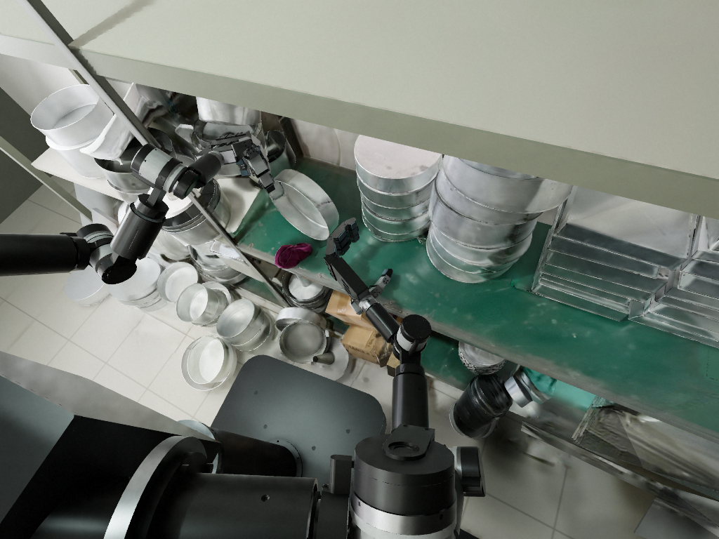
The rectangular tin seen at (578, 267) and the silver round cake pan seen at (295, 195) differ in depth, and the closer of them is the rectangular tin.
Seen from the camera, the spot at pixel (528, 176) lies at a depth of 28.0 inches.
Measured from the camera, the closer of the spot at pixel (90, 382) and the purple cloth seen at (291, 259) is the spot at pixel (90, 382).
Going straight from the purple cloth seen at (291, 259) to the rectangular tin seen at (578, 267) covers 31.1 inches.
Of the spot at pixel (210, 116) and the spot at pixel (593, 260), the camera is closer to the spot at pixel (593, 260).
